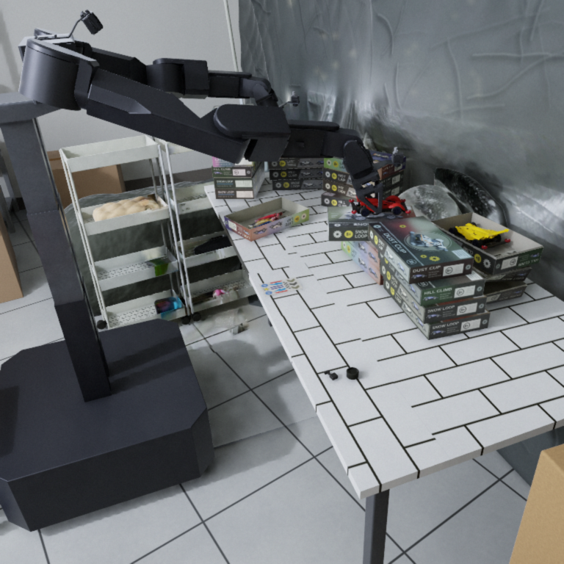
Please estimate how far the car kit box at (352, 253) lies from the surface at (392, 167).
1. 0.39 m 2. 0.67 m
1
Please estimate how far the open kit box at (515, 260) lies from the trolley at (147, 264).
1. 4.94 m 2. 0.91 m 3. 1.60 m 4. 2.81 m
3
Please estimate how far the surface at (11, 437) lies from the surface at (394, 257).
1. 0.34 m 2. 1.18 m 3. 0.63 m
2
Please estimate how far the surface at (178, 149) lies from the surface at (217, 123).
1. 1.00 m 2. 0.43 m 3. 1.53 m 4. 0.66 m
1
Please estimate how far the surface at (308, 273) lies from the surface at (196, 91).
1. 2.26 m 2. 1.08 m 3. 0.74 m 4. 1.56 m
3
Determine whether the surface at (394, 257) is located at a distance greater than 0.8 m from the camera.
1. Yes 2. No
1
What's the distance to the trolley at (147, 264) from the camera position?
1. 2.31 m 2. 1.35 m
1
What's the distance to the car kit box at (352, 253) from the camera position?
1. 2.49 m 2. 1.41 m
2
